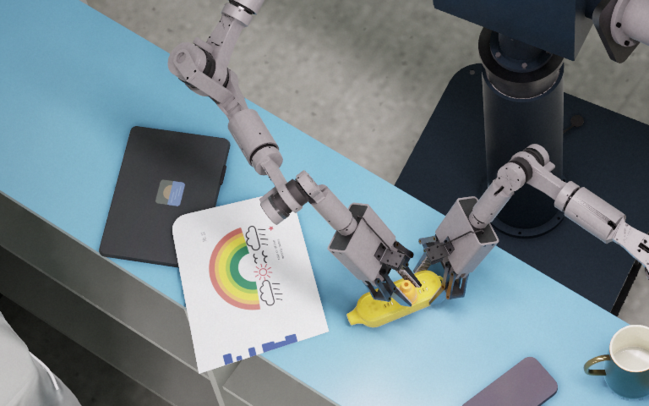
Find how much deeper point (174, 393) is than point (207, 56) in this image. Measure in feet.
3.3 feet.

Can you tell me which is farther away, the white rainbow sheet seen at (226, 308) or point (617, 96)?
Point (617, 96).

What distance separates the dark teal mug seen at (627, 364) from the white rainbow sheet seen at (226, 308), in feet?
2.3 feet.

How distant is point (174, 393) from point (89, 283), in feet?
1.3 feet.

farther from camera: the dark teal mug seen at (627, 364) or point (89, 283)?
Point (89, 283).

